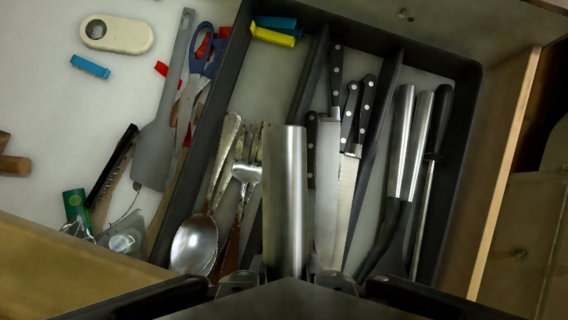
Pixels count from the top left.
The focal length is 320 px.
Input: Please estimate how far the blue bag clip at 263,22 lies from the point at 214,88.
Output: Roughly 13 cm
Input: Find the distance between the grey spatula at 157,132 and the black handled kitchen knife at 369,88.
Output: Roughly 30 cm
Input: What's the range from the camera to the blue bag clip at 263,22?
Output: Roughly 45 cm
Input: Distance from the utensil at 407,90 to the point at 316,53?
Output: Roughly 13 cm
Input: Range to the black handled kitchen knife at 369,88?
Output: Roughly 44 cm
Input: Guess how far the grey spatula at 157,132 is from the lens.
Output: Roughly 44 cm
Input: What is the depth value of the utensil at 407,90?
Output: Roughly 43 cm
